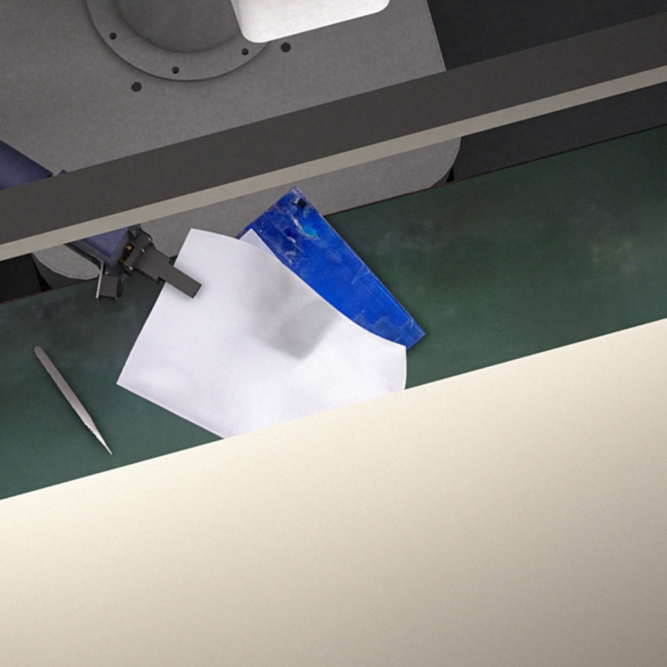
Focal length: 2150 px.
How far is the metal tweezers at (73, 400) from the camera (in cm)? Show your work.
Actual size ≈ 13.5 cm
Opposite edges: (35, 347), (111, 453)
Size in the image = √((111 − 35)² + (453 − 347)²) = 130 px
Distance from the camera = focal length × actual size ÷ size in the image = 2150 × 13.5 ÷ 130 = 223.3 cm
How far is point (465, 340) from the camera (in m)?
2.184
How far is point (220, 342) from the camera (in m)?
2.030
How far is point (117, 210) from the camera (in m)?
1.328
